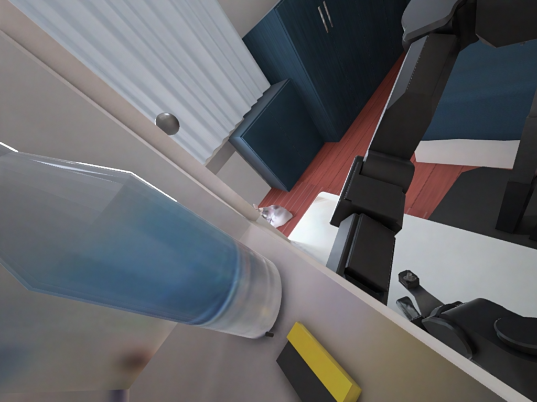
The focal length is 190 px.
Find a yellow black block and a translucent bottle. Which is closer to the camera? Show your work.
Yellow black block: pixel (304, 371), depth ≈ 11.7 cm
Translucent bottle: pixel (42, 235), depth ≈ 6.7 cm
Depths: 6.7 < 11.7
Closer to the camera: translucent bottle
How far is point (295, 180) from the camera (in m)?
2.27
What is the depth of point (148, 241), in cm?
8.7
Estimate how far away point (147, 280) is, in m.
0.09
